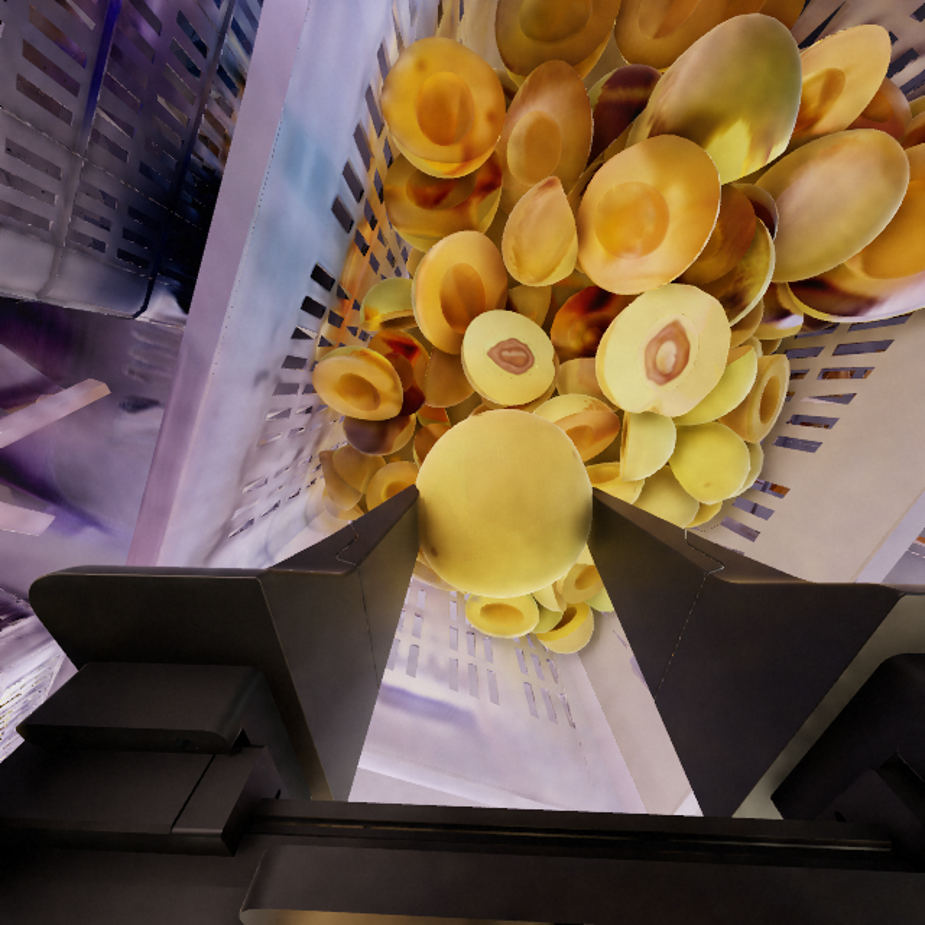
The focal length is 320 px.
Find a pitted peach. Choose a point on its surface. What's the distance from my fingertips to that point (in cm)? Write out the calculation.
Where the fingertips would meet: pixel (500, 501), depth ≈ 11.0 cm
Pitted peach: pixel (652, 237), depth ≈ 15.5 cm
Ahead = object depth - fingertip depth = 15.5 - 11.0 = 4.5 cm
Right of the fingertips ≈ 8.0 cm
Down from the fingertips ≈ -12.3 cm
Distance = √(ahead² + right² + down²) = √(4.5² + 8.0² + (-12.3)²) = 15.3 cm
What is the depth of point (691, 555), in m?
0.062
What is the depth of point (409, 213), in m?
0.191
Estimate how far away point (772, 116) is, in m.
0.137
